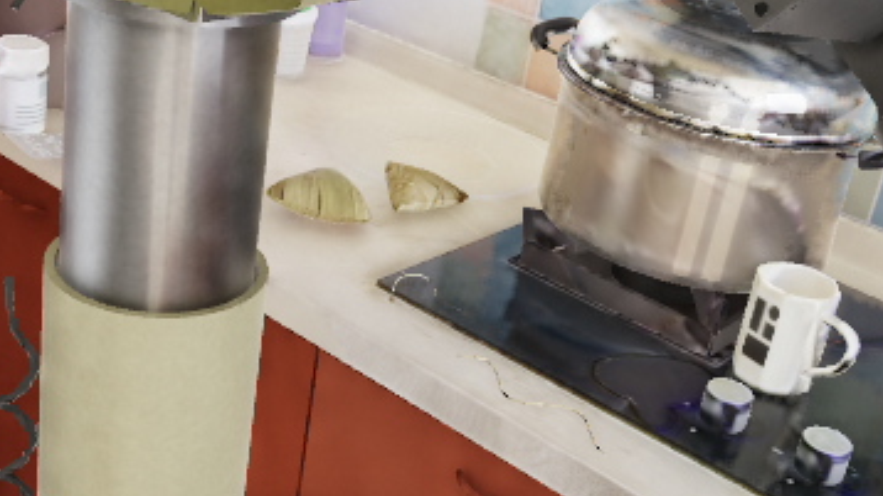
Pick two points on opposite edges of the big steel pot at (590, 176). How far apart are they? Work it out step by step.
Physical size ≈ 28.3 cm
Edge pixels: (545, 154), (835, 225)
Size in pixels = √((835 − 545)² + (225 − 154)²) = 299 px
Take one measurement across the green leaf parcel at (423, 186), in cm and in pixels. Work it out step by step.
Physical size ≈ 7.9 cm
Edge pixels: (387, 186), (456, 186)
Size in pixels = 456 − 387 = 69 px
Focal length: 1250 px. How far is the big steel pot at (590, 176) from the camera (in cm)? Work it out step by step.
Distance = focal length × physical size ÷ size in pixels = 1250 × 28.3 ÷ 299 = 118.3 cm
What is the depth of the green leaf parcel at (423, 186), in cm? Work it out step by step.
Distance = focal length × physical size ÷ size in pixels = 1250 × 7.9 ÷ 69 = 143.1 cm
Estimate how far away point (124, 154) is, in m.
0.781
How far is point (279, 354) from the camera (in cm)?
126.5
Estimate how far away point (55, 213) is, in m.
1.474
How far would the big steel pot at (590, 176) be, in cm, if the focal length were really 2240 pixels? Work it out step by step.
Distance = focal length × physical size ÷ size in pixels = 2240 × 28.3 ÷ 299 = 212.0 cm
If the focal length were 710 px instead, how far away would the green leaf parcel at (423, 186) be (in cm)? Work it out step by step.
Distance = focal length × physical size ÷ size in pixels = 710 × 7.9 ÷ 69 = 81.3 cm
